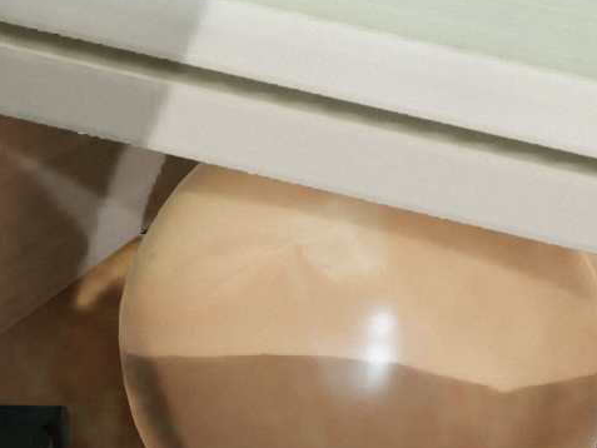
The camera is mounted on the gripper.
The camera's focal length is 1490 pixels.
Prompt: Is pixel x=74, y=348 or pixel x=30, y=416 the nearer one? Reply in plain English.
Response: Pixel x=30, y=416 is closer.

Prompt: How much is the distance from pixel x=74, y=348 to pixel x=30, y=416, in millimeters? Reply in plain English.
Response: They're about 48mm apart.

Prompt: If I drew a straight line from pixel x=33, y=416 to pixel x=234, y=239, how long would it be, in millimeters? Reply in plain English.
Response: Roughly 34mm.

